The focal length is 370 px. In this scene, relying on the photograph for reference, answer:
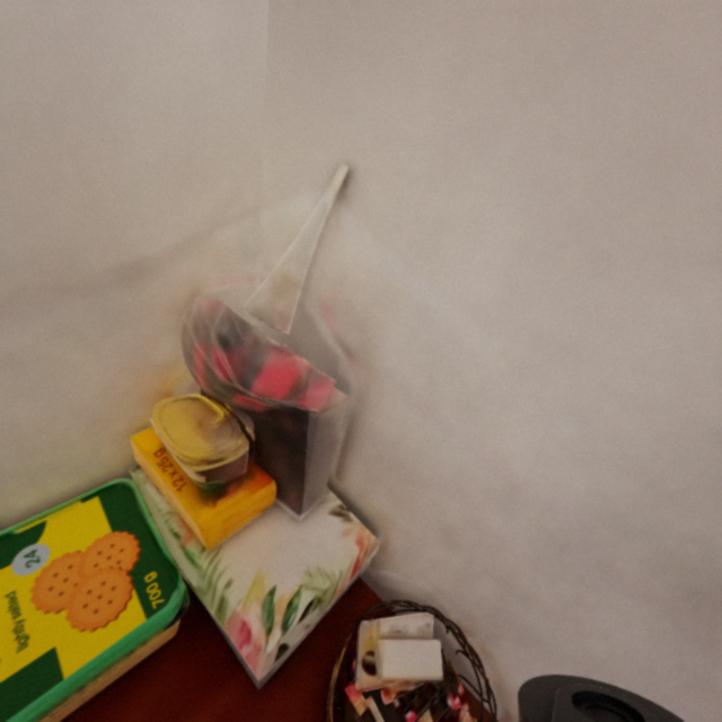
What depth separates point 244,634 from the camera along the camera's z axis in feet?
1.29

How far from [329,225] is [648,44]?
281 millimetres

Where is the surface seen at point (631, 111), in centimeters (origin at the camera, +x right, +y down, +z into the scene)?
(16.3, -15.0, 22.6)

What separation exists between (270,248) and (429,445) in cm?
32.0

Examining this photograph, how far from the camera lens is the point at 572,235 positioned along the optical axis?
10.50 inches

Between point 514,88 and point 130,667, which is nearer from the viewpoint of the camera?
point 514,88

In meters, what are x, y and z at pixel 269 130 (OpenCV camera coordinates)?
(-0.104, -0.260, 0.422)

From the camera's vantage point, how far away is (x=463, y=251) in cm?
32.3

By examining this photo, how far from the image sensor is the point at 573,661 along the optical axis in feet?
1.30

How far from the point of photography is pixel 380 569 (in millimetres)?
584

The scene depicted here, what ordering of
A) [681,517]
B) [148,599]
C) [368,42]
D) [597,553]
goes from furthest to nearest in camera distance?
[148,599] > [597,553] > [368,42] > [681,517]

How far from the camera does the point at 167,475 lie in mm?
461

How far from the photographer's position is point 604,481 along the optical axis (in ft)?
1.02

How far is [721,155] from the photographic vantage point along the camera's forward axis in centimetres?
20.8

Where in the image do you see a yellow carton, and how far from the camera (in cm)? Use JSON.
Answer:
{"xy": [240, 500], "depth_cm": 45.5}

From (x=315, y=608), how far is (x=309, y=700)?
0.394 feet

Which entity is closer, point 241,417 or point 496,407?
point 496,407

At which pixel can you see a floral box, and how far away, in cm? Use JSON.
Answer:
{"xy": [270, 556], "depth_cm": 46.1}

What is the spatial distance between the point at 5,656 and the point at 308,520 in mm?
308

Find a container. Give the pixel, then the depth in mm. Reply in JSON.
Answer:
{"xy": [225, 467], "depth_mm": 436}
